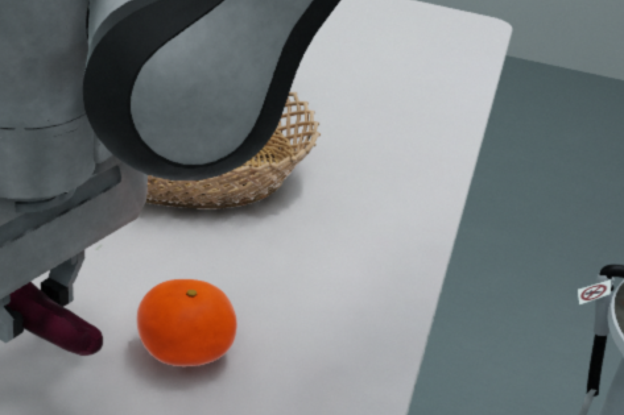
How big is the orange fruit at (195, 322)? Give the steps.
Real span ≈ 7.4 cm
Edges: (137, 322), (237, 322)
Apparent span = 237 - 137 = 100 px
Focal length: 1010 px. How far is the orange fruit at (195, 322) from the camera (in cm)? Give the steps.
Distance = focal length * real span / apparent span = 1010 * 7.4 / 100 = 74.7 cm
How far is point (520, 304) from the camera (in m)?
2.221
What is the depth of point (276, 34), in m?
0.484
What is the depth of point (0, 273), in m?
0.629
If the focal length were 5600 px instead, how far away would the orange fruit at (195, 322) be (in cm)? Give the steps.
Distance = focal length * real span / apparent span = 5600 * 7.4 / 100 = 414.4 cm
